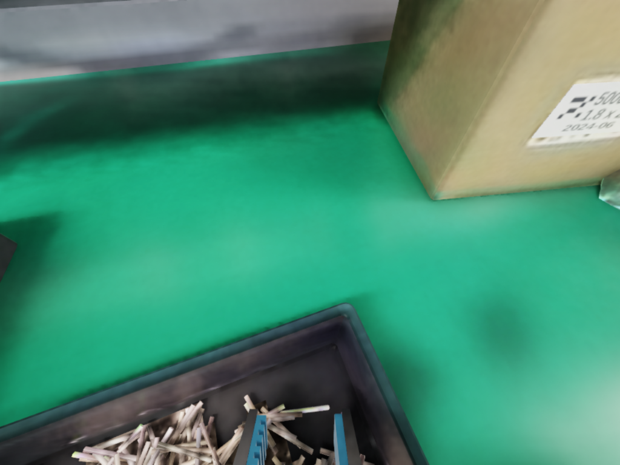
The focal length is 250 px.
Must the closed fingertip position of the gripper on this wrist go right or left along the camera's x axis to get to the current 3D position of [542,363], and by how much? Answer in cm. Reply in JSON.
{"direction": "right", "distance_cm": 13.5}

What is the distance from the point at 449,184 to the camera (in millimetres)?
201

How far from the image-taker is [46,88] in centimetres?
33.7

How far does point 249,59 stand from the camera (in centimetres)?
39.4

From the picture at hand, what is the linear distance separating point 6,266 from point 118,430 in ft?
0.492

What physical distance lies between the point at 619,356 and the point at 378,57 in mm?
436

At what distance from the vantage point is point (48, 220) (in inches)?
7.98

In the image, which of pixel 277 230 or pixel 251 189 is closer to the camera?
pixel 277 230

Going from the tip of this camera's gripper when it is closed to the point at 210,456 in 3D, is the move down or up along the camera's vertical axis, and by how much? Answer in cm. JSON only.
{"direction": "down", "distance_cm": 1.7}

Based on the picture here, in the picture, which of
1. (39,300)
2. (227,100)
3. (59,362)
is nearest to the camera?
(59,362)

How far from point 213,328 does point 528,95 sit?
0.232 m

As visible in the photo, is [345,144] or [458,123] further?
[345,144]

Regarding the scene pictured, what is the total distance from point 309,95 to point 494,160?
231mm

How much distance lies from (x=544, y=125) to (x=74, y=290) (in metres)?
0.328

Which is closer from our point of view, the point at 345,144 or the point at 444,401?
the point at 444,401

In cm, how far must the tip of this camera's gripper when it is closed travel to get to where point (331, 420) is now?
2.5

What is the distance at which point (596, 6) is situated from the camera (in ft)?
0.378

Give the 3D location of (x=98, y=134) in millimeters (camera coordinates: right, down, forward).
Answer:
(-229, -106, 273)

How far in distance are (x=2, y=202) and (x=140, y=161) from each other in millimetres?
110

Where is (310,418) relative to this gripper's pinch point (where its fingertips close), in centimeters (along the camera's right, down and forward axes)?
(0.5, 0.9, 1.8)

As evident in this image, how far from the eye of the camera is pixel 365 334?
11.2 centimetres

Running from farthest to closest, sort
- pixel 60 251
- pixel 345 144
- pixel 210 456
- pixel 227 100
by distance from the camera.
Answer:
pixel 227 100
pixel 345 144
pixel 60 251
pixel 210 456

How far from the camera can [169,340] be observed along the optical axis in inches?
5.87

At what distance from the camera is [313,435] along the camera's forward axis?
121 millimetres

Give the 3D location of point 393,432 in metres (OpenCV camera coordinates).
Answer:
(0.032, 0.077, 0.097)

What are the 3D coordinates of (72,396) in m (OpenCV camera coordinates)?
(-0.125, 0.086, 0.132)

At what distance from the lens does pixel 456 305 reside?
16.2 centimetres
